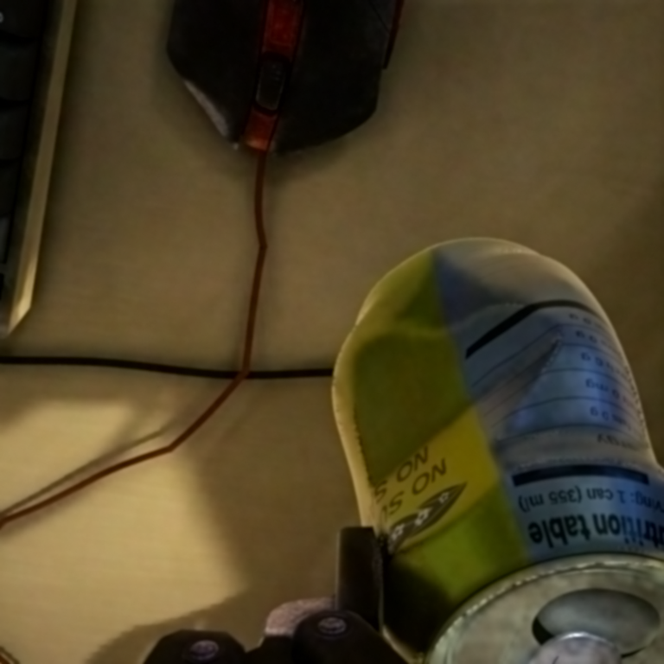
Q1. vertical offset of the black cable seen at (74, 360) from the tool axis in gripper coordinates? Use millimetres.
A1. 11 mm up

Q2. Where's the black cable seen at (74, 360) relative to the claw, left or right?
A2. left

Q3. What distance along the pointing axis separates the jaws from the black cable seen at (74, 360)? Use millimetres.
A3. 146 mm

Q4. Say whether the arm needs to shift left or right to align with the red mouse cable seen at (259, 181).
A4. left

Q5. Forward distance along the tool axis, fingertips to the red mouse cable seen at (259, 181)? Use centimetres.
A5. 11.3 cm

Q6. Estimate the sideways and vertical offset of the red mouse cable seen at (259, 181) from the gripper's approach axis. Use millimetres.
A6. 70 mm to the left, then 81 mm up

